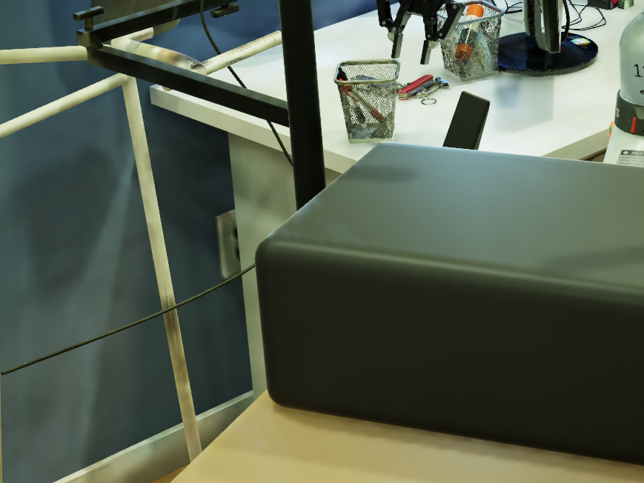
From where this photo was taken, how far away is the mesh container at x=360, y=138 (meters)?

3.28

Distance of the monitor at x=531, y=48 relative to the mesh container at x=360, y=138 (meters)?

0.43

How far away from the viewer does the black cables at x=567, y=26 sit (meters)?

3.53

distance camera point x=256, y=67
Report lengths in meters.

3.64

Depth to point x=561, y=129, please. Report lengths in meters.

3.26

